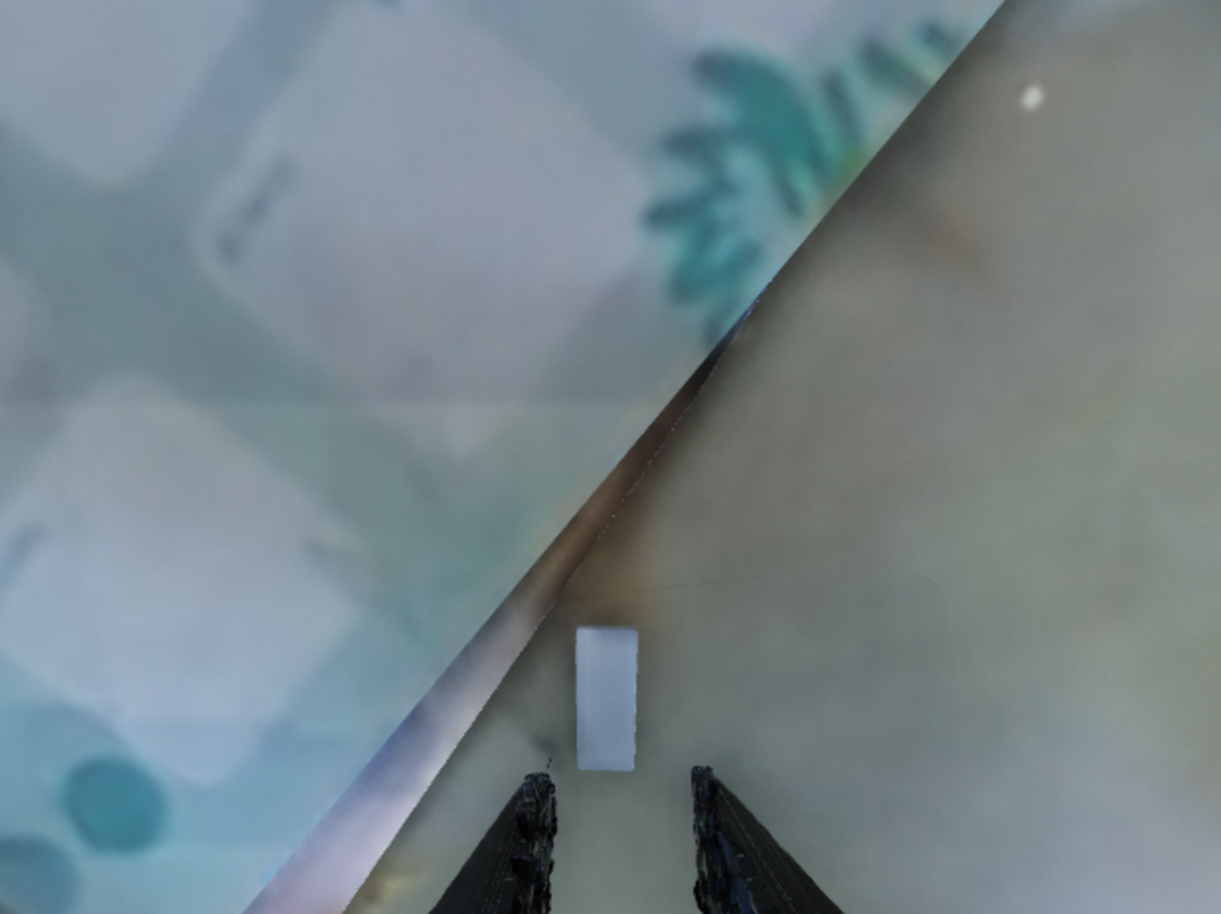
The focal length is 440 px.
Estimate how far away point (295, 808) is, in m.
0.083
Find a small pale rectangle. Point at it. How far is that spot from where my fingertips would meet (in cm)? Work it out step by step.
Where the fingertips would meet: at (621, 803), depth ~ 7.8 cm
Small pale rectangle: at (613, 723), depth ~ 9.0 cm
Forward = object depth - fingertip depth = 9.0 - 7.8 = 1.2 cm
Right of the fingertips ~ -0.1 cm
Down from the fingertips ~ -0.7 cm
Straight-line distance = sqrt(forward**2 + right**2 + down**2) = sqrt(1.2**2 + (-0.1)**2 + (-0.7)**2) = 1.4 cm
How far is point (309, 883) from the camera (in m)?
0.092
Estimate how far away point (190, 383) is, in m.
0.076
